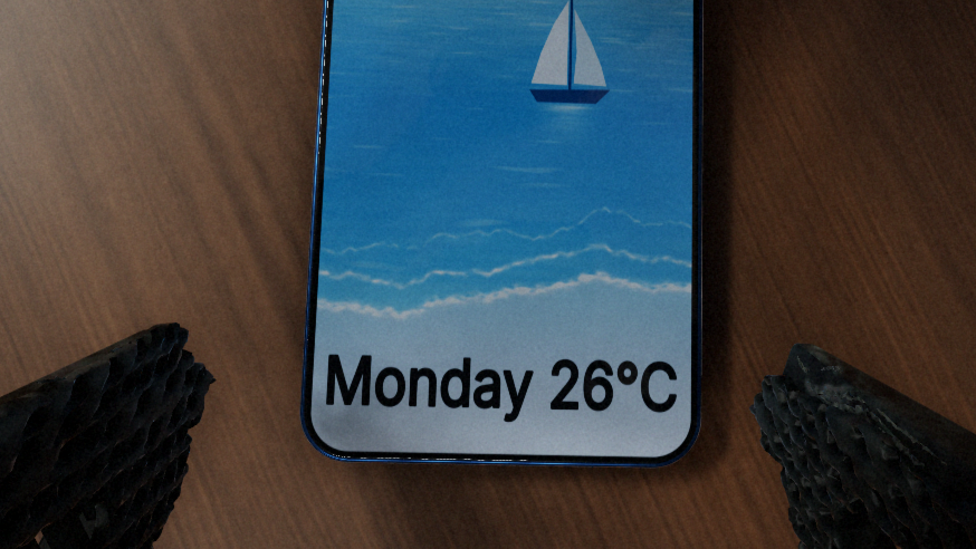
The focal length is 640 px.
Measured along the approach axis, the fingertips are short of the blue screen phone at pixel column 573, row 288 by 27 millimeters.
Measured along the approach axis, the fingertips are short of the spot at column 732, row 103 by 59 millimeters.
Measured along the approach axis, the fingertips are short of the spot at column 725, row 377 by 24 millimeters.
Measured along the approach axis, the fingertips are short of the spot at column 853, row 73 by 64 millimeters.
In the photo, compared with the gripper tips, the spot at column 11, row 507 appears lower.
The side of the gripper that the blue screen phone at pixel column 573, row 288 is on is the right.
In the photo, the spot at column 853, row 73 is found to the right of the gripper.
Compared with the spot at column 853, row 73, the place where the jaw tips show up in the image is lower.
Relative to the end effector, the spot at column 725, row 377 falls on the right.
